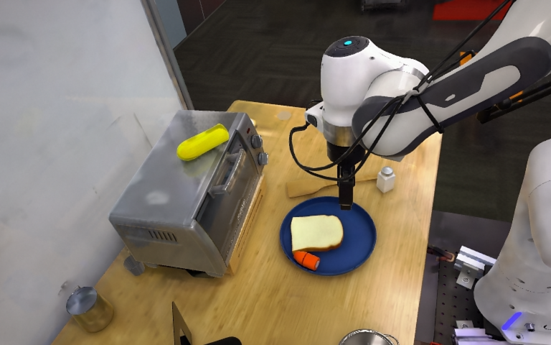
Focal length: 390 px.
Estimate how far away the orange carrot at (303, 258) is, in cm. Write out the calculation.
True size ≈ 6.4 cm
Endpoints: (294, 254), (318, 264)
Apparent size = sqrt((318 - 294)^2 + (264 - 254)^2) = 26 px
Depth = focal length * true size / apparent size = 390 * 6.4 / 26 = 96.0 cm
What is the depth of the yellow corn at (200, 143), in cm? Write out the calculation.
True size ≈ 13.1 cm
Endpoints: (177, 155), (227, 130)
Apparent size = sqrt((227 - 177)^2 + (155 - 130)^2) = 56 px
Depth = focal length * true size / apparent size = 390 * 13.1 / 56 = 91.2 cm
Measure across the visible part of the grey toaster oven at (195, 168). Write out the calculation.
True size ≈ 42.2 cm
Endpoints: (157, 268), (218, 111)
Apparent size = sqrt((218 - 157)^2 + (268 - 111)^2) = 168 px
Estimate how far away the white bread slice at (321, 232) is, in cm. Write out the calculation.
True size ≈ 13.3 cm
Endpoints: (291, 235), (343, 231)
Apparent size = sqrt((343 - 291)^2 + (235 - 231)^2) = 52 px
Depth = focal length * true size / apparent size = 390 * 13.3 / 52 = 99.8 cm
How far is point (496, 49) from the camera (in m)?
0.456
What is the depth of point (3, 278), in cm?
79.7
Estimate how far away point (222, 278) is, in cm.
95.6
